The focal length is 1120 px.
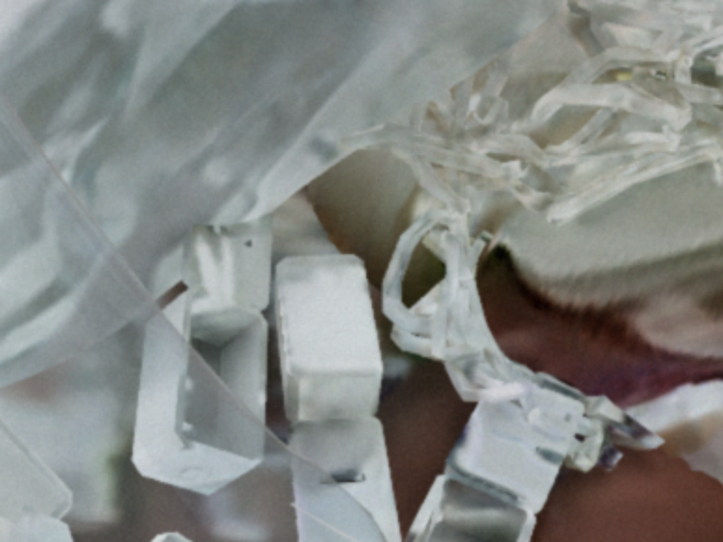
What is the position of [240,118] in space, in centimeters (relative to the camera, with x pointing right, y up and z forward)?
(-1.8, 2.2, 16.2)

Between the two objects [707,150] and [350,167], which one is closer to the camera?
[707,150]

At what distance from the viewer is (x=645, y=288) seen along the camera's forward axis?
18.5 cm

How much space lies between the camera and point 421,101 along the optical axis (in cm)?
18.3

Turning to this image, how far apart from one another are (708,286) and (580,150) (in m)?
0.031

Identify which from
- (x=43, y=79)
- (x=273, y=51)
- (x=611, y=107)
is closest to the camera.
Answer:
(x=43, y=79)

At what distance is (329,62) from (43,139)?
0.154 feet

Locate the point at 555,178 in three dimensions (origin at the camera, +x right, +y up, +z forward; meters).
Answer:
(0.032, 0.015, 0.185)

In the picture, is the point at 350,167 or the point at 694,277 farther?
the point at 350,167

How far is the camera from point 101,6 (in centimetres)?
11.7

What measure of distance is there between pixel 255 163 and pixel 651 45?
0.219 feet

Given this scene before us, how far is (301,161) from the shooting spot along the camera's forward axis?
182 mm

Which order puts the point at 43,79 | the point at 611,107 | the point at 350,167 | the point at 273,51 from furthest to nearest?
the point at 350,167 → the point at 611,107 → the point at 273,51 → the point at 43,79

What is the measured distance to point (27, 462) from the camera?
11.2 centimetres

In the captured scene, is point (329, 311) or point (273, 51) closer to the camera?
point (273, 51)

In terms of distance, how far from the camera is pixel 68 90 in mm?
129

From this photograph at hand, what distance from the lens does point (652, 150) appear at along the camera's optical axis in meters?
0.172

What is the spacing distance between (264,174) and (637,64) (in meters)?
0.061

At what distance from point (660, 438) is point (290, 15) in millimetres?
87

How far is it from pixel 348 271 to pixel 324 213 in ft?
0.099

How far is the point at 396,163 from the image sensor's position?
0.198m

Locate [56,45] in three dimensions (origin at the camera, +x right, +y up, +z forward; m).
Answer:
(-0.033, 0.024, 0.119)

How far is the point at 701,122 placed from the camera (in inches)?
7.09
